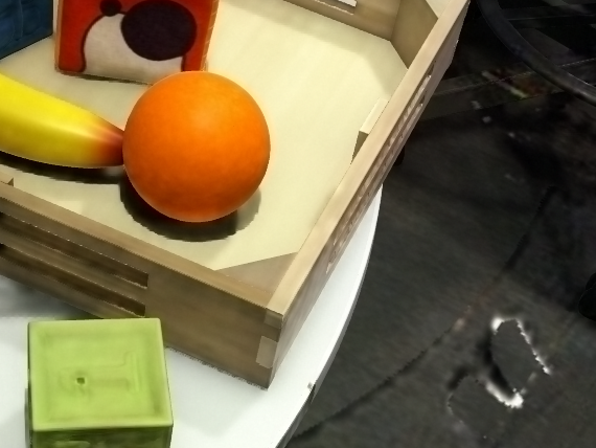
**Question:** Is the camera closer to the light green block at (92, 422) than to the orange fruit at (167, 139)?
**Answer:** yes

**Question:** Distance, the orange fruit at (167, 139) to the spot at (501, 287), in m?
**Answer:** around 1.14 metres

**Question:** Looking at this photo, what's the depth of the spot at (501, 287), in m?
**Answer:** around 1.65 metres

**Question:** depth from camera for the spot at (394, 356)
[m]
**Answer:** around 1.54 metres

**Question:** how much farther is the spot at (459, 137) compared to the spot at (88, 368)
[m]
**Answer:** around 1.37 metres

